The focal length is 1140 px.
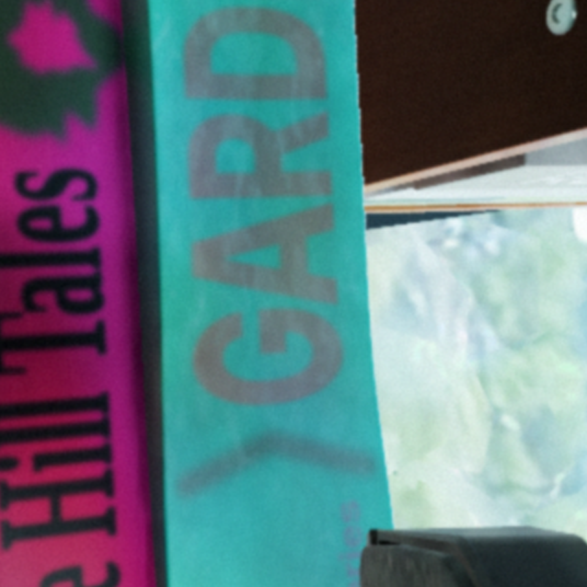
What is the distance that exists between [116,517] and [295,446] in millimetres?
23

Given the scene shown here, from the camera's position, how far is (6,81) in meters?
0.127

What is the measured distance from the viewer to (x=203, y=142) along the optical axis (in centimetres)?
13.1

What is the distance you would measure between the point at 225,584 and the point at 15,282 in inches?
1.70

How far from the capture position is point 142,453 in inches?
5.25

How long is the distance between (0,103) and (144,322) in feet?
0.098

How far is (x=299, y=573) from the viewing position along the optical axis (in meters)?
0.137

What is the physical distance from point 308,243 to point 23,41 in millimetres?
40

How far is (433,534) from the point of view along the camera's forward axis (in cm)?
7.1

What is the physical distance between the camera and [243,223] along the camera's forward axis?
0.438 ft

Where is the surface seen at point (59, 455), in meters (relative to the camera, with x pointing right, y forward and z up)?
(-0.027, 0.128, -0.019)

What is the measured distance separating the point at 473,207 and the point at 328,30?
0.744 ft

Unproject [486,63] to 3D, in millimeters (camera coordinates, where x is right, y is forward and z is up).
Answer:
(37, 230, 45)

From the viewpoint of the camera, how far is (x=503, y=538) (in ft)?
0.208

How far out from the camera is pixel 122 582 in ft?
0.428

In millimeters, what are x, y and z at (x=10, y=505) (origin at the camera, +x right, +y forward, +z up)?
(-32, 125, -24)

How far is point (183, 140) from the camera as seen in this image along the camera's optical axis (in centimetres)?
12.9
